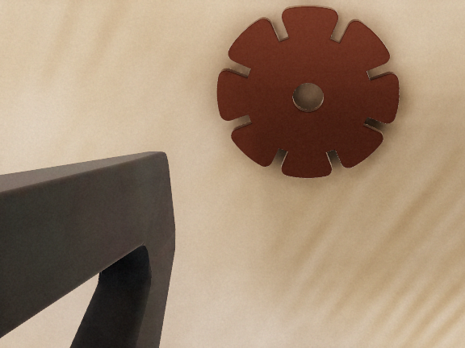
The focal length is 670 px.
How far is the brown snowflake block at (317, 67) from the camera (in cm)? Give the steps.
Actual span ≈ 2.7 cm
Endpoints: (285, 150), (338, 17)
Span in pixels = √((338 − 285)² + (150 − 17)²) = 143 px
Depth = focal length × actual span / span in pixels = 670 × 2.7 / 143 = 12.7 cm
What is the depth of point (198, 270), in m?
0.143
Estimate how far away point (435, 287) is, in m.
0.145
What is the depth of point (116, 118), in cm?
12.6
